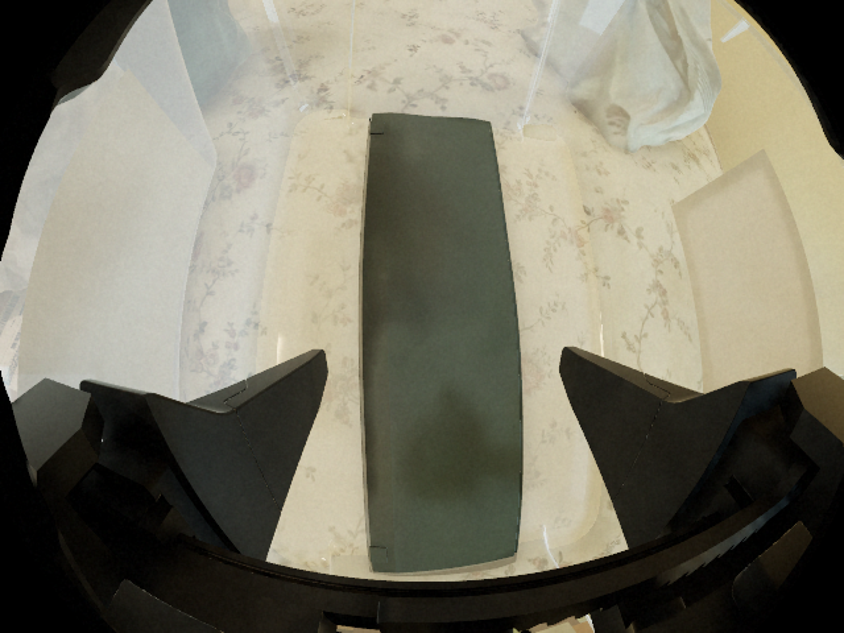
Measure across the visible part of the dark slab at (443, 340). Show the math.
True size ≈ 12.8 cm
Opposite edges: (358, 344), (519, 338)
Size in pixels = √((519 - 358)² + (344 - 338)²) = 161 px
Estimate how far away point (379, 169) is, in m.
0.257
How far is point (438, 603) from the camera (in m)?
0.023
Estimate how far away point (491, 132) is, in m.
0.289
